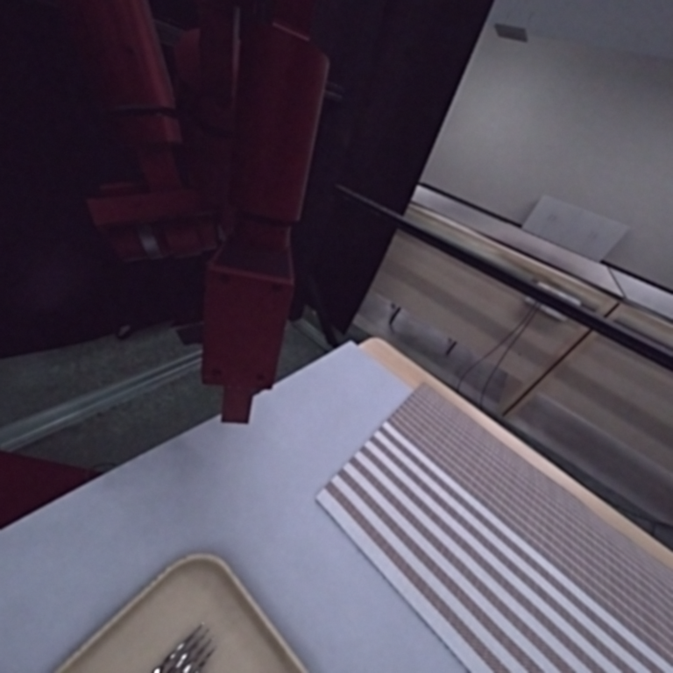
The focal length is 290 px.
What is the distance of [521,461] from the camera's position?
1.471ft

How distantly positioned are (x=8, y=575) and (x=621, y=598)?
1.875 feet

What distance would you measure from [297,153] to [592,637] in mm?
495

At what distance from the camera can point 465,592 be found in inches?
11.11

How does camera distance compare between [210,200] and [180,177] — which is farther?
[180,177]

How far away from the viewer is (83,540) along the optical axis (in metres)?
0.235

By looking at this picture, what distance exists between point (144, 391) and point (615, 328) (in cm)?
153.7

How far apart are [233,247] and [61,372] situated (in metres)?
1.256

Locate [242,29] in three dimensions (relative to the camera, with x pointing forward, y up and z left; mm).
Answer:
(144, 152, 47)

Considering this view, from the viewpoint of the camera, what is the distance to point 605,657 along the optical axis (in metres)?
0.274

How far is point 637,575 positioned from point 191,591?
491mm

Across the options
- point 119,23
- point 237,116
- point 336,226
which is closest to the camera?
point 237,116

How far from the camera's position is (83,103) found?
753 millimetres

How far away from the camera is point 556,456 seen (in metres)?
1.410

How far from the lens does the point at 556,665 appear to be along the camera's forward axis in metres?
0.259

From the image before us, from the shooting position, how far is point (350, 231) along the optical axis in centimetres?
135.7

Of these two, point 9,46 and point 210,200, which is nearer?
point 210,200

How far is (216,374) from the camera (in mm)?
172

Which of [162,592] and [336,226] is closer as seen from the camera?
[162,592]

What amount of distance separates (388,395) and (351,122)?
110.7 centimetres

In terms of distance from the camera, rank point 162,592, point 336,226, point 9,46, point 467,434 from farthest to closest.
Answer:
point 336,226
point 9,46
point 467,434
point 162,592

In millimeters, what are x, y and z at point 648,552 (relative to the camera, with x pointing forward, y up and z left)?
(402, -298, -431)

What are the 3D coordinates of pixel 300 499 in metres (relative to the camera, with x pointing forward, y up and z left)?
(0.308, -0.172, 0.038)
